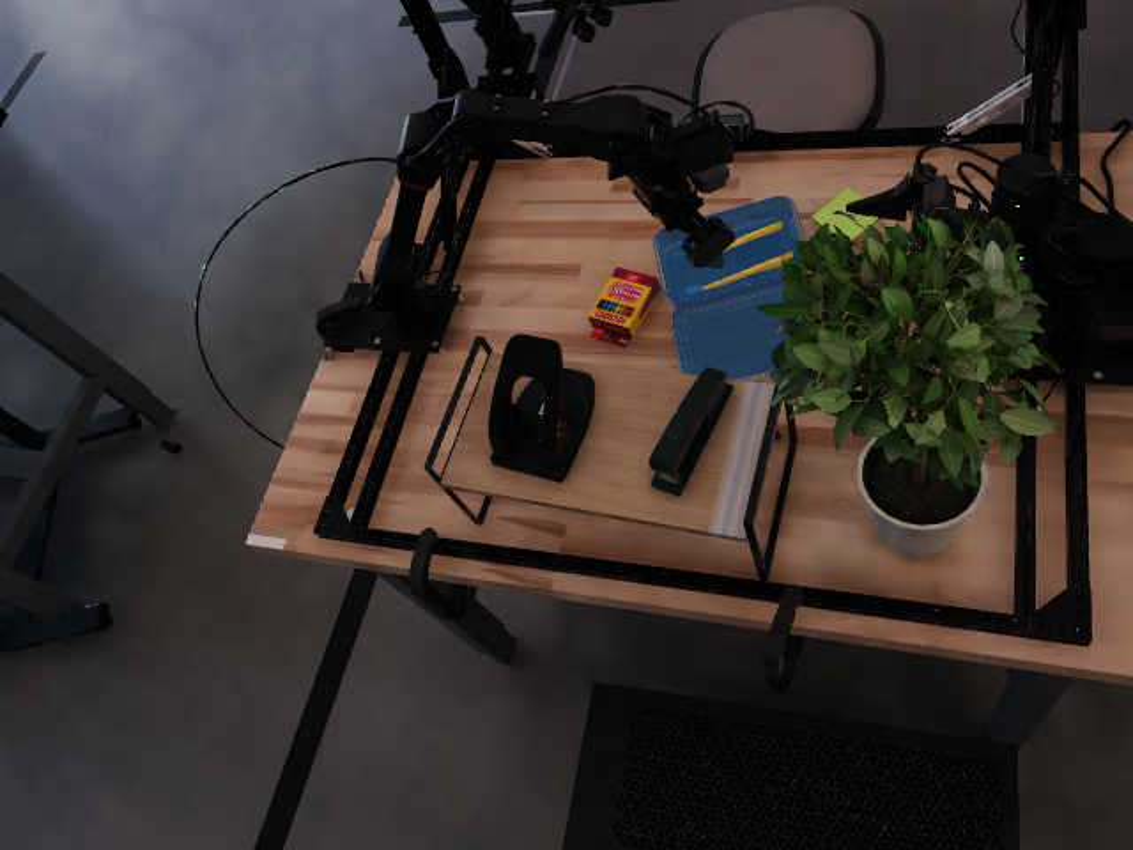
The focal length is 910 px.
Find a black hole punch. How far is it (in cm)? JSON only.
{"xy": [567, 394], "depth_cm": 113.3}
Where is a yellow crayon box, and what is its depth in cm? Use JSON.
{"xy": [636, 301], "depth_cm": 134.3}
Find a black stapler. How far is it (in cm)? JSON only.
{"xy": [684, 440], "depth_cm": 101.1}
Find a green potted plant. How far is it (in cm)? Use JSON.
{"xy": [923, 487], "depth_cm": 99.6}
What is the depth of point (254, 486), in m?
2.49
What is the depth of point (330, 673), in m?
2.15
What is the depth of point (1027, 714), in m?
1.35
